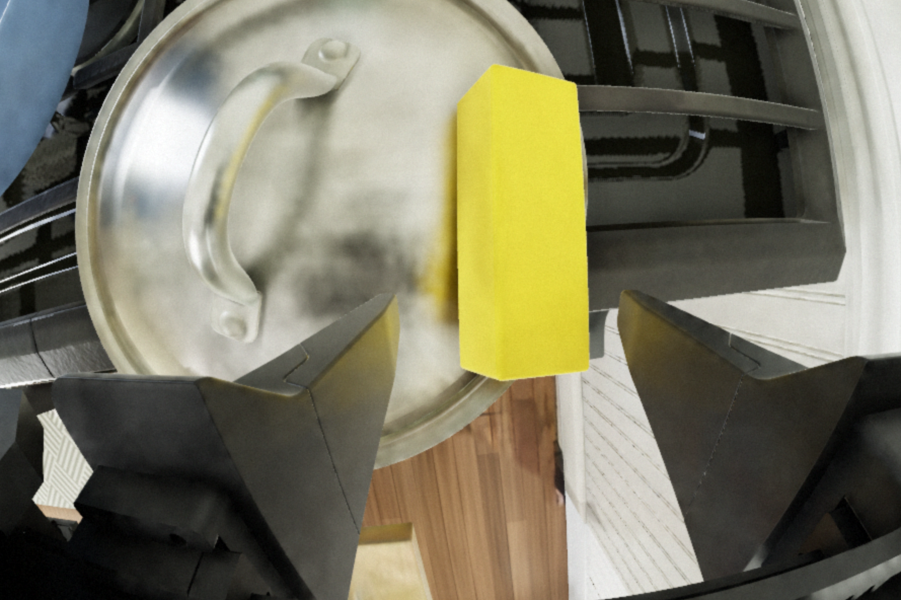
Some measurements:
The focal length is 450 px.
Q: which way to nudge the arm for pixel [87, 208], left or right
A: Left
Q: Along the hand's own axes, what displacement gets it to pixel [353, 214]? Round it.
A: Left: 4 centimetres / up: 2 centimetres / forward: 3 centimetres
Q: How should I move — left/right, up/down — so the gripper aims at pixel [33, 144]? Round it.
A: Left: 19 centimetres / up: 7 centimetres
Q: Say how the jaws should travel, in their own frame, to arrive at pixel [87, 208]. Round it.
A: Left: 16 centimetres / up: 3 centimetres / forward: 4 centimetres
